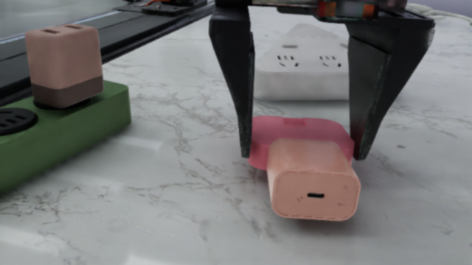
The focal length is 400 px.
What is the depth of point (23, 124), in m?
0.233
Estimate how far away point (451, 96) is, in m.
0.416
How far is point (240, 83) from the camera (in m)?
0.219
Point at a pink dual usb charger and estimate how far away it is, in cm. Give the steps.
Pixel: (58, 78)
Endpoints: (60, 25), (70, 105)
Size in pixels = √((70 − 60)² + (105 − 25)²) = 81 px
Actual size ≈ 5.2 cm
Depth = focal length × actual size ÷ size in pixels = 400 × 5.2 ÷ 81 = 25.7 cm
